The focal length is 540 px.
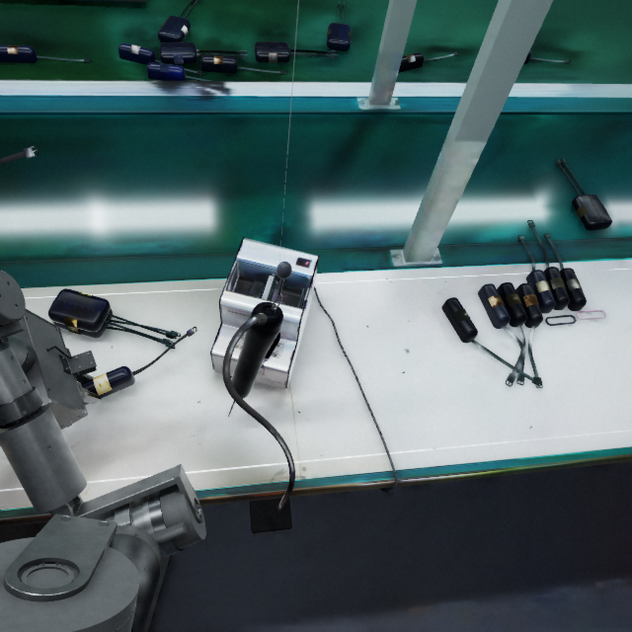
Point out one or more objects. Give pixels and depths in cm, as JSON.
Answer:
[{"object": "dark screwdriver cable", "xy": [265, 423], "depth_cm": 69.4}, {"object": "black cylinder", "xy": [261, 345], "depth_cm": 70.6}]

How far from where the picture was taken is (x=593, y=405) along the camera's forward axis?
97.2cm

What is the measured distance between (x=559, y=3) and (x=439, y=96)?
654 mm

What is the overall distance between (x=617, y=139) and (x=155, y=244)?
1.151 m

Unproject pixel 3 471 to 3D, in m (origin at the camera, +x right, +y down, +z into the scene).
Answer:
(-0.471, 0.234, 0.818)

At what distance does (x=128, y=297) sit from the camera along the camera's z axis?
98.7 centimetres

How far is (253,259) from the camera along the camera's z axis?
2.864 feet

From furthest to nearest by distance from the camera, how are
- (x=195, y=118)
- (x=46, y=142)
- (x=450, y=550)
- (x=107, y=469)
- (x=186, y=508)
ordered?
(x=450, y=550), (x=195, y=118), (x=46, y=142), (x=107, y=469), (x=186, y=508)

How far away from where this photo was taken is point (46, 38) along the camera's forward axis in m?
1.337

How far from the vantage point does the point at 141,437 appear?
0.863 metres

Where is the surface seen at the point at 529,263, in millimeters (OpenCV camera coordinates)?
(442, -109, 1123)

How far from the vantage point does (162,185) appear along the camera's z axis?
1.140 meters

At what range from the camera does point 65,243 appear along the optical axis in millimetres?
1044

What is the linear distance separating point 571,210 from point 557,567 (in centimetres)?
105.3

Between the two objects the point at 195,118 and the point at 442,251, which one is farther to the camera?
the point at 195,118

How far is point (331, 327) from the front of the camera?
3.274ft

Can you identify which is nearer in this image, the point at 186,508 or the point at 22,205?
the point at 186,508

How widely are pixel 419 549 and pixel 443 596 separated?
13.6 cm
